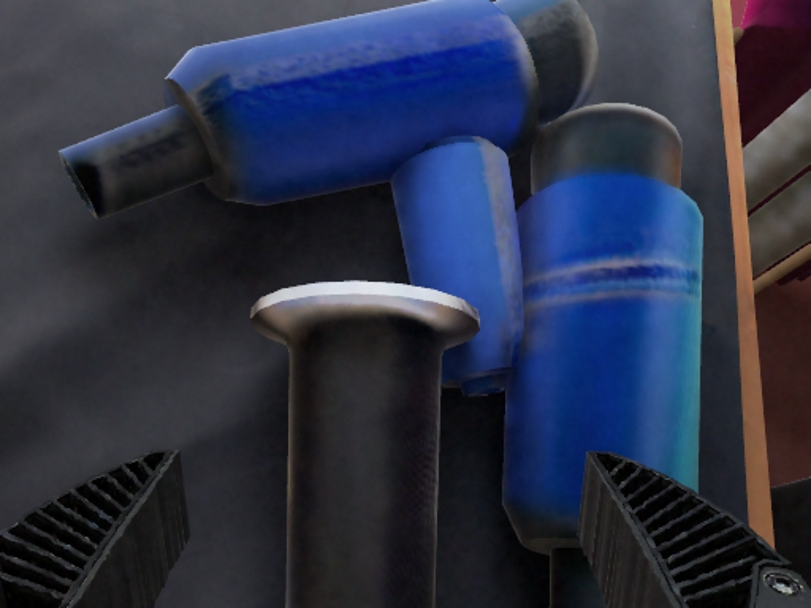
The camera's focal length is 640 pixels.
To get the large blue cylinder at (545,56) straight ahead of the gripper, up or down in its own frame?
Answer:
up
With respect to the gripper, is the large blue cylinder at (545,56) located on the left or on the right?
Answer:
right
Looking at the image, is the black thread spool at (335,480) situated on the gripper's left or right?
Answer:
left
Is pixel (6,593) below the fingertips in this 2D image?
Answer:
yes
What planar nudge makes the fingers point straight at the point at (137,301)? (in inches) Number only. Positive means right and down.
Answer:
(-3.9, -0.6)
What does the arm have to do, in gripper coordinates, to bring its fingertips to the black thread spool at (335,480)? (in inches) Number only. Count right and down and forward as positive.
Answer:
(-0.6, 0.6, 0.3)
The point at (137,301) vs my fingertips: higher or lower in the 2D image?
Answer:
higher
